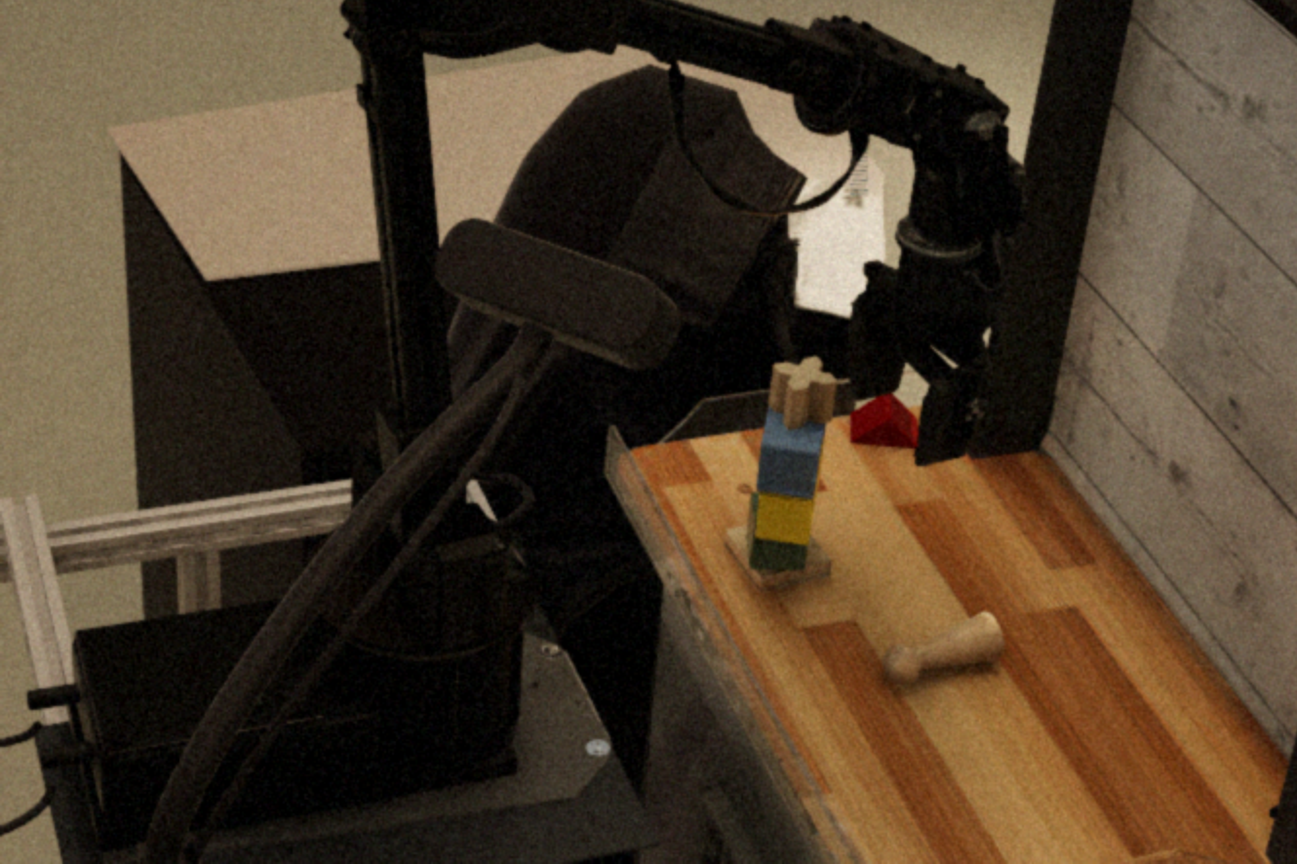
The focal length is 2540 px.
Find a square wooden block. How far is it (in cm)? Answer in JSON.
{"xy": [767, 580], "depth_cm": 132.5}
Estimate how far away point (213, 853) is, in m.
1.099
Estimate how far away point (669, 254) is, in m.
1.623
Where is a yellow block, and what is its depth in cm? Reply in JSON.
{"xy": [786, 525], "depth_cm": 129.1}
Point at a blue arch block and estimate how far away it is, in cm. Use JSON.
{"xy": [798, 465], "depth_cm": 127.2}
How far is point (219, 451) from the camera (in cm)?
166.2
